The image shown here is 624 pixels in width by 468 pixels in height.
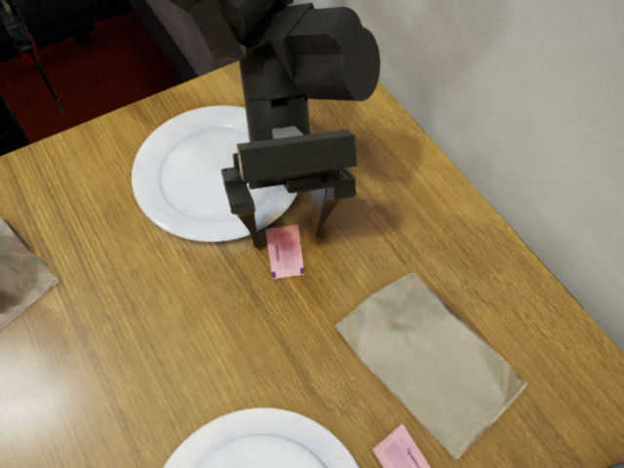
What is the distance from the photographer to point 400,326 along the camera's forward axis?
24.31 inches

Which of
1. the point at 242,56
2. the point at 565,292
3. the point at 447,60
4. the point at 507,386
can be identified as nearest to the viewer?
the point at 242,56

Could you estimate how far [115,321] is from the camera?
620mm

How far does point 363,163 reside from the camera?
2.380ft

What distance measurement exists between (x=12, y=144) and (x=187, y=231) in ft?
1.674

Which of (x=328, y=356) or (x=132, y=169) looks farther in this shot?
(x=132, y=169)

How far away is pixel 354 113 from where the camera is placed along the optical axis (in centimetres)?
76.5

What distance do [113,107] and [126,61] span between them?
0.616ft

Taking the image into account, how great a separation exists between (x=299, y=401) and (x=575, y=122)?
13.86 inches

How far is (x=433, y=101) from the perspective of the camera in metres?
0.753

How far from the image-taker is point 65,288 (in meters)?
0.639

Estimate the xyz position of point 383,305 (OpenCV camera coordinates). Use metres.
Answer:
(0.071, 0.071, 0.627)

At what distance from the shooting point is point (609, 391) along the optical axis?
58.7 centimetres

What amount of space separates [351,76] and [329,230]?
0.217 meters

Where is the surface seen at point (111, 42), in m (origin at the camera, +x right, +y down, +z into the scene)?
(-0.621, -0.594, 1.971)

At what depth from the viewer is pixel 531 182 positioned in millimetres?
657

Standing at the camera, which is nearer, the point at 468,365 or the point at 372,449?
the point at 372,449
